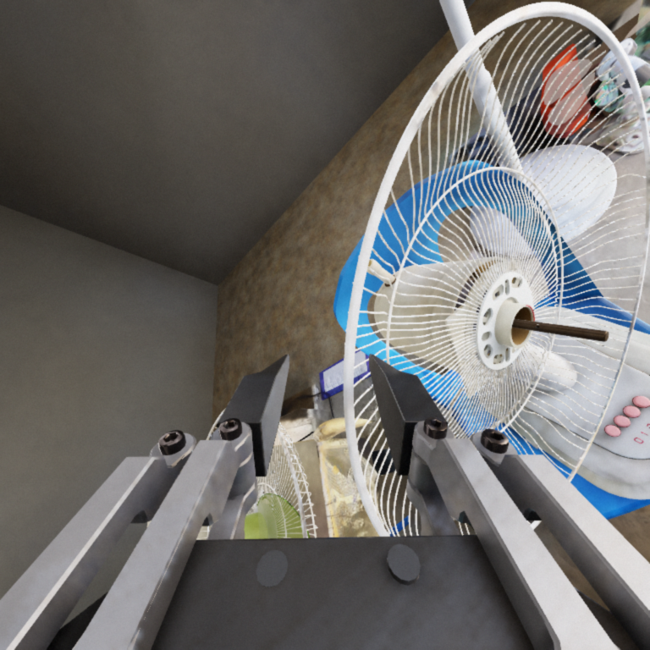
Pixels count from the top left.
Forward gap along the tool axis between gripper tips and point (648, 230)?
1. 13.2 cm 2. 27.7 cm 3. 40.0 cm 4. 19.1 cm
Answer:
4. 19.1 cm
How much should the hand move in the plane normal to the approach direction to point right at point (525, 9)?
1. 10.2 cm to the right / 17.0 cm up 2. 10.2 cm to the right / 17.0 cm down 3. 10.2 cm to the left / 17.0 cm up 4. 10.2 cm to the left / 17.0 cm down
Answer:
1. 10.2 cm to the right / 17.0 cm up
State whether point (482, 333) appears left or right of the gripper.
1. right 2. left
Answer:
1. right
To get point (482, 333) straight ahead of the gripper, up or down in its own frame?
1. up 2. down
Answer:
2. down
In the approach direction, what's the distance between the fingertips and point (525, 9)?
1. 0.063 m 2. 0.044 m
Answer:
1. 0.063 m
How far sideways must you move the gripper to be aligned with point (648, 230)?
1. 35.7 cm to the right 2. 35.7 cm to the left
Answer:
1. 35.7 cm to the right
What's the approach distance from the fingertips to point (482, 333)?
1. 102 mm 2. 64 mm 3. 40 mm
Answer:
1. 102 mm
